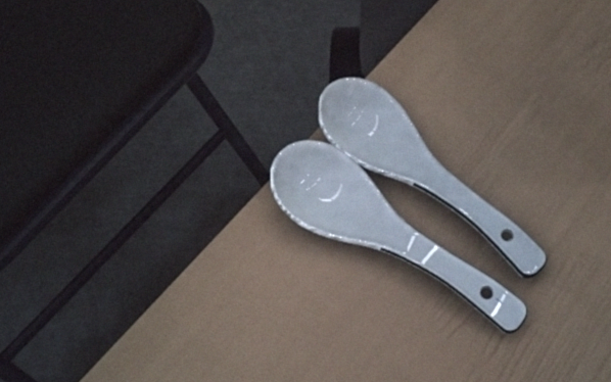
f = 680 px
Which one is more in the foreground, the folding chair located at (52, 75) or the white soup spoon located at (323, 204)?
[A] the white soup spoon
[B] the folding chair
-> A
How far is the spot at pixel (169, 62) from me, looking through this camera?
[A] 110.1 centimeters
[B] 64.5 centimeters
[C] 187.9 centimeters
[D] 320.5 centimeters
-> B
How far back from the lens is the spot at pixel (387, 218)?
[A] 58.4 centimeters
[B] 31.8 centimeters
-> B
